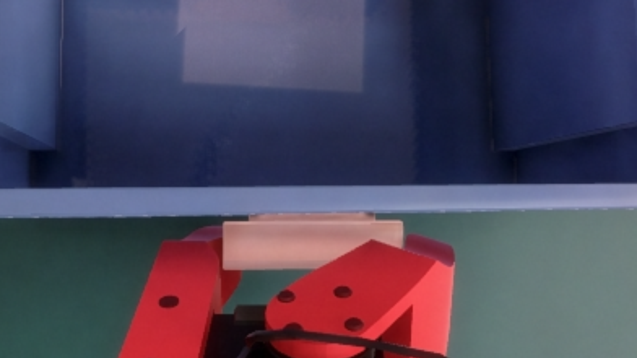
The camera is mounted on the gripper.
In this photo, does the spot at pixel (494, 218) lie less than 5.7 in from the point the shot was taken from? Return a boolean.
false

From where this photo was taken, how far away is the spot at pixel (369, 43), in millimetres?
193 mm

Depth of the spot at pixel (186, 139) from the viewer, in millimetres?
183 mm

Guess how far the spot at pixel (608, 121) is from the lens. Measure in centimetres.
14.9 cm

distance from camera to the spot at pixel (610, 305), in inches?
8.4 in

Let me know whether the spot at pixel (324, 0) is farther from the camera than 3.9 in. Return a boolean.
true

